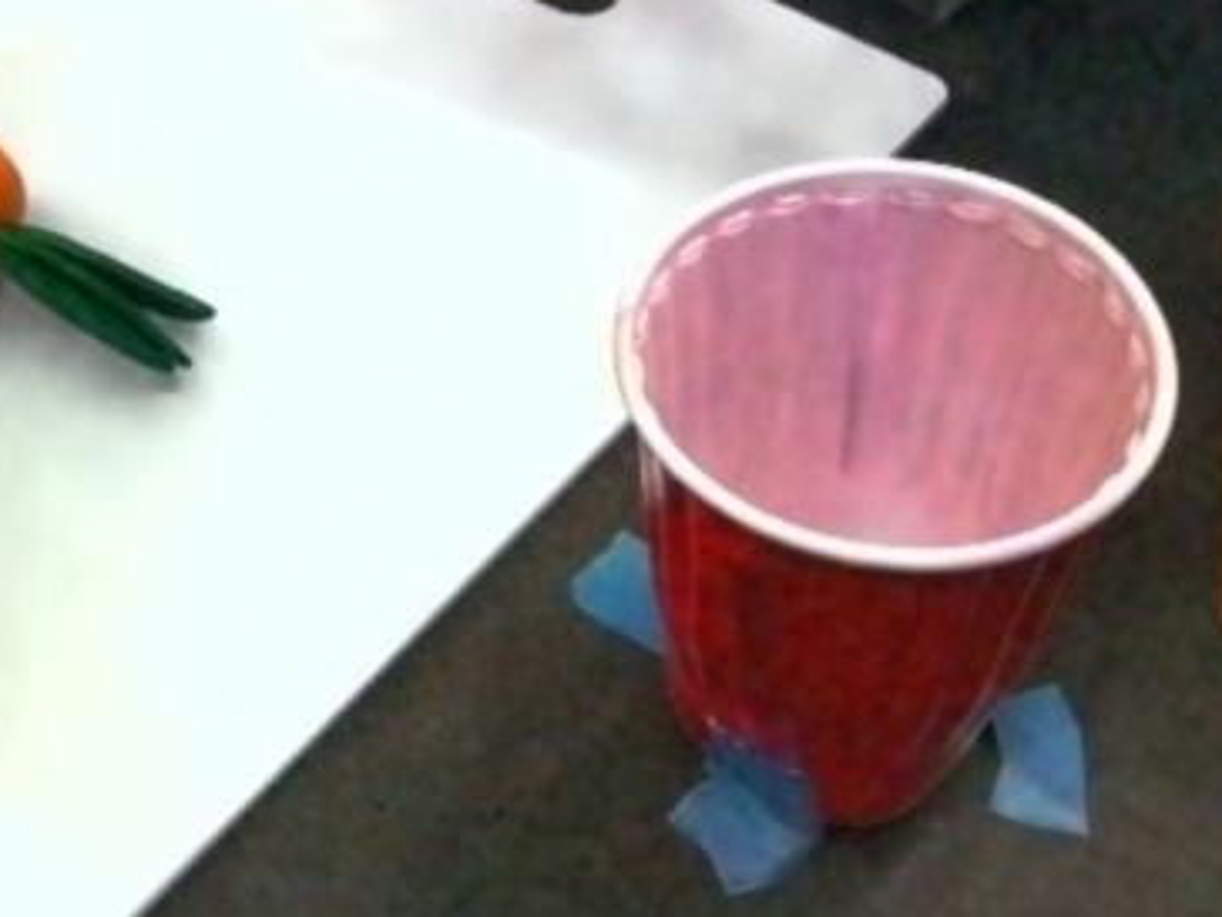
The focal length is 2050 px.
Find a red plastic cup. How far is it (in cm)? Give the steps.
Pixel: (904, 495)
Edge pixels: (804, 855), (932, 164)
Apparent size = √((932 − 804)² + (855 − 164)²) = 703 px
True size ≈ 14.2 cm
Depth = focal length × true size ÷ apparent size = 2050 × 14.2 ÷ 703 = 41.4 cm
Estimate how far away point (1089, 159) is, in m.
0.558
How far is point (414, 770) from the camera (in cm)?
42.9
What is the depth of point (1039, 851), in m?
0.414
